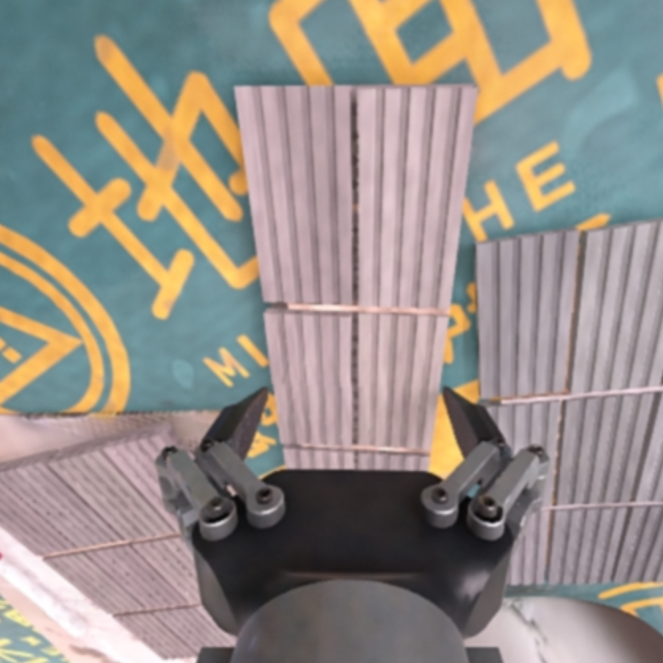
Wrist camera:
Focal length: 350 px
- the white marker pen at pixel (x=48, y=606) z-depth: 40.0 cm
- measured depth of point (x=443, y=202): 14.9 cm
- closer to viewer point (x=651, y=632) vs point (x=338, y=592): Point (x=338, y=592)
- camera depth of point (x=160, y=643): 40.2 cm
- spatial distance the white marker pen at pixel (x=48, y=606) to point (x=546, y=622): 47.9 cm
- shallower of point (x=486, y=503) and point (x=632, y=506): Point (x=486, y=503)
- sensor-to-point (x=546, y=622) distance: 28.2 cm
